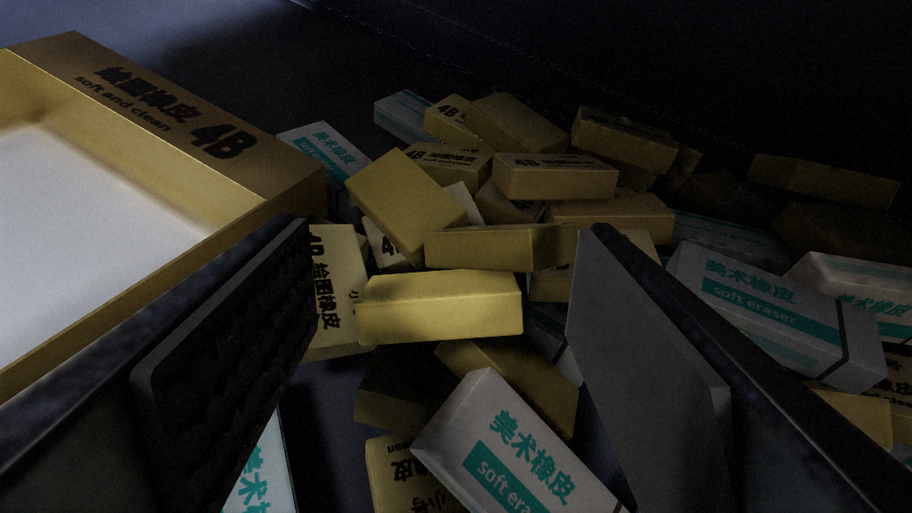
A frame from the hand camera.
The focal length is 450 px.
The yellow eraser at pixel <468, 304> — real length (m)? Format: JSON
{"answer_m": 0.037}

